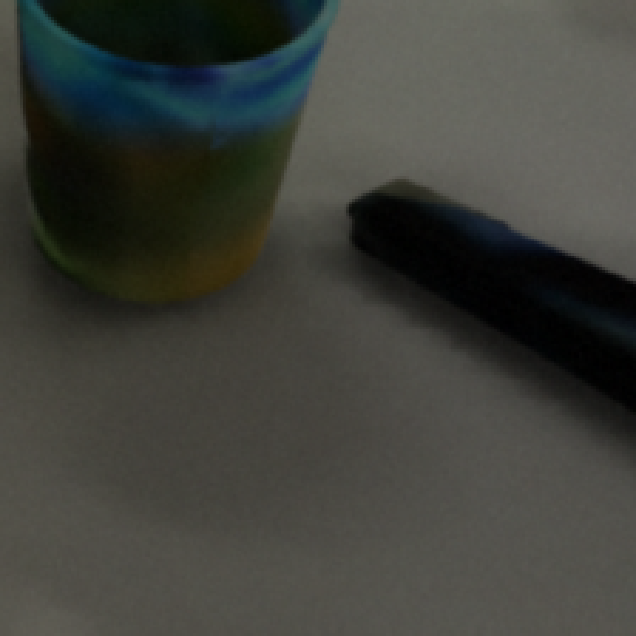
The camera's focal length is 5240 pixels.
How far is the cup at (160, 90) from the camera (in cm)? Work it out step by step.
True span ≈ 6.5 cm
Endpoints: (19, 90), (308, 90)
Span in the image = 308 − 19 = 289 px
Distance from the camera = focal length × true span ÷ span in the image = 5240 × 6.5 ÷ 289 = 117.9 cm
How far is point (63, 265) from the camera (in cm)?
119.2
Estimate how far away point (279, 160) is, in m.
1.18
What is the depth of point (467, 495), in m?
1.16
